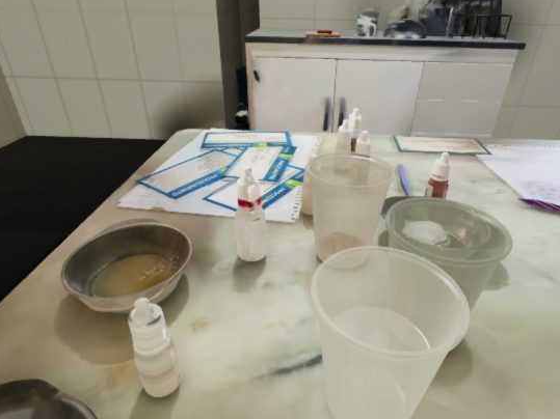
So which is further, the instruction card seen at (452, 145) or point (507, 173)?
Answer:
the instruction card seen at (452, 145)
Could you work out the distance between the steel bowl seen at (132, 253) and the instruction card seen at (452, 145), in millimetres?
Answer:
497 millimeters
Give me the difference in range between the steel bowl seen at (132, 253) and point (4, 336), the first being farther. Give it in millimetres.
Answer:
66 millimeters
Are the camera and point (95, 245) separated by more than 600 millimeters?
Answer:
no
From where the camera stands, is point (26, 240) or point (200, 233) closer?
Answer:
point (200, 233)
